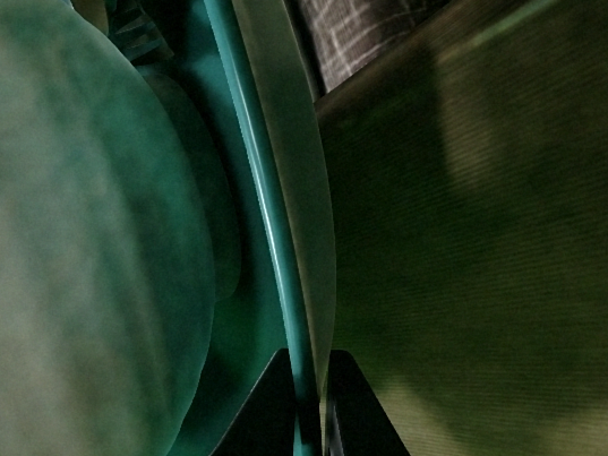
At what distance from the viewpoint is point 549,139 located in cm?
14.6

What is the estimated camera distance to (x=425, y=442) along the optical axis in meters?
0.224

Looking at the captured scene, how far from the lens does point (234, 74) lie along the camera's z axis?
7.4 cm

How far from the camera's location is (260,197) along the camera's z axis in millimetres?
78

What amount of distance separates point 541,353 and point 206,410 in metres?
0.114

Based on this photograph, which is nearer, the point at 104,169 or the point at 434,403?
the point at 104,169

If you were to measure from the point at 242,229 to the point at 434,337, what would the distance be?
7.1cm

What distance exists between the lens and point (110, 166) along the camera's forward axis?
12.4 centimetres

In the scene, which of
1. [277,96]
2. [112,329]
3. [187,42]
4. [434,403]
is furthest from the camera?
[434,403]

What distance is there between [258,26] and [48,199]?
4.5 centimetres

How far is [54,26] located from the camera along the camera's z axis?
5.23 inches

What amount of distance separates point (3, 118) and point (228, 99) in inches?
2.16

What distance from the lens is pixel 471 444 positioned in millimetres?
202

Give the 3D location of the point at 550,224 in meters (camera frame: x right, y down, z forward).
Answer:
(0.057, -0.001, 0.152)

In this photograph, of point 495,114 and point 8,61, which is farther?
point 495,114

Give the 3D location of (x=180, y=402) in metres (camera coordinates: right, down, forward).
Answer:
(-0.027, 0.039, 0.148)

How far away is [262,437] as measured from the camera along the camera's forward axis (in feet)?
0.248

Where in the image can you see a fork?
(152, 6)
